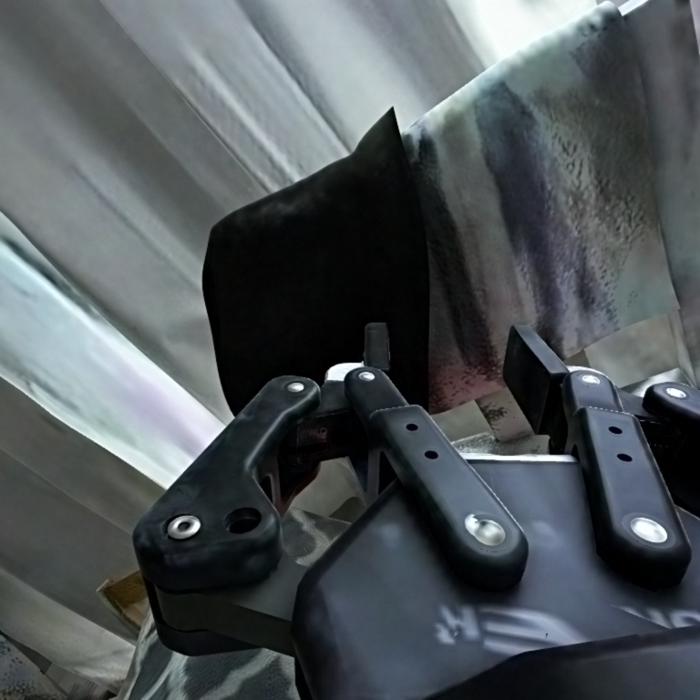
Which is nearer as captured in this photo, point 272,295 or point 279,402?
point 279,402

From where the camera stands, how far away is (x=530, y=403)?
0.14 metres

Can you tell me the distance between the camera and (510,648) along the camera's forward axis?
61 mm

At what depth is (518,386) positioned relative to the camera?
155mm

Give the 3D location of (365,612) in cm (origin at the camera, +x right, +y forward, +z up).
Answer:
(0.2, 6.5, -3.7)

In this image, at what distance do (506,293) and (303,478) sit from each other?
0.17 metres

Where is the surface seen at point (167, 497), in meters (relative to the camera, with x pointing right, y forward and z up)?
(-0.032, 0.082, -0.026)

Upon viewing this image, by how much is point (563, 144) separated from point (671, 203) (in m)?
0.08

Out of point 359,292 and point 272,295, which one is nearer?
point 359,292

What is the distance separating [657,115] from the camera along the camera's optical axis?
0.23 meters

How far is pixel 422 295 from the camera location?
0.742 feet

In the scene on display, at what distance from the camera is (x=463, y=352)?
274 mm

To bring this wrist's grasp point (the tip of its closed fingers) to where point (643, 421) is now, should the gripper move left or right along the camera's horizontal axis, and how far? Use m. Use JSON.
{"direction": "right", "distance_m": 0.038}

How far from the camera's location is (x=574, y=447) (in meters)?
0.10

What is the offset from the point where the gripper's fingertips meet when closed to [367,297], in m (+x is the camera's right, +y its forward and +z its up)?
(-0.025, 0.078, 0.026)

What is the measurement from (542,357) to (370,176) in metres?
0.15

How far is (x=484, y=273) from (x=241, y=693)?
412 mm

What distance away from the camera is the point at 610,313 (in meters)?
0.27

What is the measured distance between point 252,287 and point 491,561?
232 mm

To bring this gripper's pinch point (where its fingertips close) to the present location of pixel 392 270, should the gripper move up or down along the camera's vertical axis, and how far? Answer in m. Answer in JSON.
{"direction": "up", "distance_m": 0.039}

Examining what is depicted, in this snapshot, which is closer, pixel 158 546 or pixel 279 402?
pixel 158 546

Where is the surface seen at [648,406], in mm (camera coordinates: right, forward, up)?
(76, 117, -14)

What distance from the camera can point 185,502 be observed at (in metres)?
0.08

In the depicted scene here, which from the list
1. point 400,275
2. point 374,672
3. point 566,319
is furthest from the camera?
point 566,319

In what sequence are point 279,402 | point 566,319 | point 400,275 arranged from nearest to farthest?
point 279,402 < point 400,275 < point 566,319

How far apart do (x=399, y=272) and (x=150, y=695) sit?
1.601 feet

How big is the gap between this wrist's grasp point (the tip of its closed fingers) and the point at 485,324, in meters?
0.10
